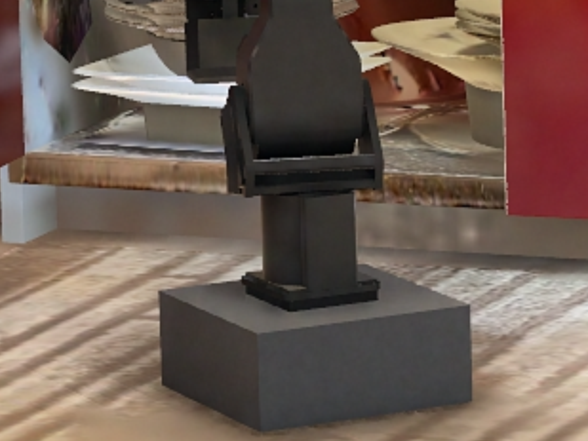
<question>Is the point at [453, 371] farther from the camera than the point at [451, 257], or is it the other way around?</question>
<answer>point at [451, 257]</answer>
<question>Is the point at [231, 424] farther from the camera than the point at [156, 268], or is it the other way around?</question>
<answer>point at [156, 268]</answer>
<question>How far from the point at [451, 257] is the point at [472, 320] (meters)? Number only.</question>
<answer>0.20</answer>
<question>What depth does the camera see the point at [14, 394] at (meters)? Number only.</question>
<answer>2.90</answer>
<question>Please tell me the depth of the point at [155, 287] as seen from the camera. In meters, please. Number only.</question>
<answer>3.18</answer>
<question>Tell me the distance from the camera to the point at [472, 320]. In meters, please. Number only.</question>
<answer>3.06</answer>
